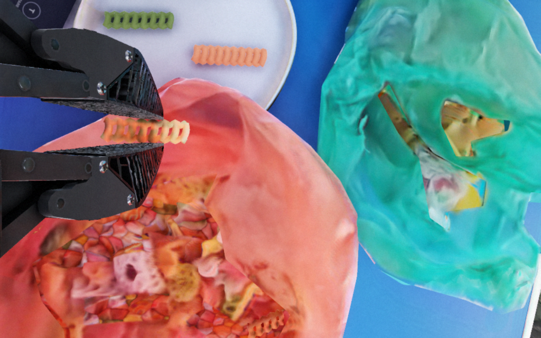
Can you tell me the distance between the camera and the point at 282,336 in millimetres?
266

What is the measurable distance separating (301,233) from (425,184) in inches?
6.82

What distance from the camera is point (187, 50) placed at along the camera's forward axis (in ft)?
0.857

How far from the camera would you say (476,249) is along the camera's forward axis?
11.11 inches

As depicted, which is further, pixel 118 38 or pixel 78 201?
pixel 118 38

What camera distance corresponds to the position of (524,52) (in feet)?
0.953

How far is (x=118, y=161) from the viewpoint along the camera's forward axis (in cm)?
13.5

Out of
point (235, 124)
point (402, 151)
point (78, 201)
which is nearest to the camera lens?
point (78, 201)

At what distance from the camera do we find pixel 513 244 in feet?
0.859

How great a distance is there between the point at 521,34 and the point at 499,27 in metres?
0.031

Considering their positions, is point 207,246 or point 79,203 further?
point 207,246

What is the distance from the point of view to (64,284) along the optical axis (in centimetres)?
24.1

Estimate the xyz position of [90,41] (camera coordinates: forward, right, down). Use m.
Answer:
(0.116, -0.062, -0.044)

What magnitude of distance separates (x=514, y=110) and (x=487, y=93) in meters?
0.025

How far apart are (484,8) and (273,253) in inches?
10.49

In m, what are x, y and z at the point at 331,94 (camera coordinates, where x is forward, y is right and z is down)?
(0.269, 0.049, -0.060)

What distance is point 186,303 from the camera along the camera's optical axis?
262 mm
